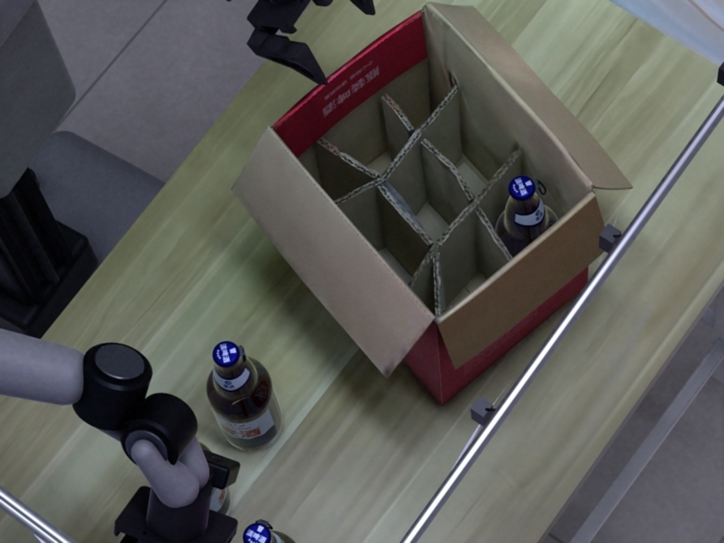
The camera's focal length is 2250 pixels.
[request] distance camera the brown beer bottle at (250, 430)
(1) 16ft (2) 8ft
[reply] 2
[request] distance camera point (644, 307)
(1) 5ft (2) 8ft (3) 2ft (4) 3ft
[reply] 2
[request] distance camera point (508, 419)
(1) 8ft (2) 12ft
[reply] 1
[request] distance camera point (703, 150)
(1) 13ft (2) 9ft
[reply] 2
